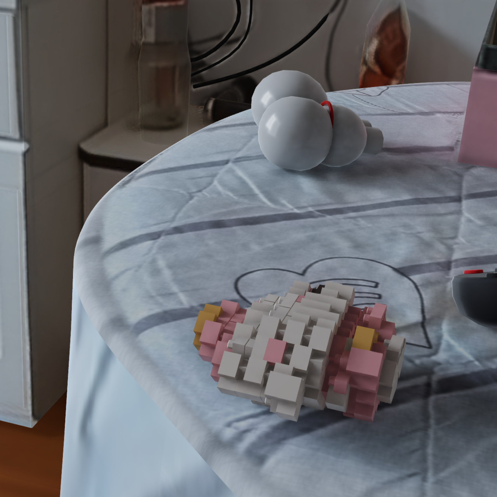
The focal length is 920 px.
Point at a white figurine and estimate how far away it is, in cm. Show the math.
Location: (279, 101)
Edges: (281, 167), (330, 102)
Size in pixels = √((330 - 281)² + (167 - 102)²) = 81 px
Physical size ≈ 4.0 cm
Depth = focal length × physical size / size in pixels = 920 × 4.0 / 81 = 45.4 cm
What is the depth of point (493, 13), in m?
0.556
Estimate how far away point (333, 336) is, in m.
0.242
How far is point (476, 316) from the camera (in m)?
0.282
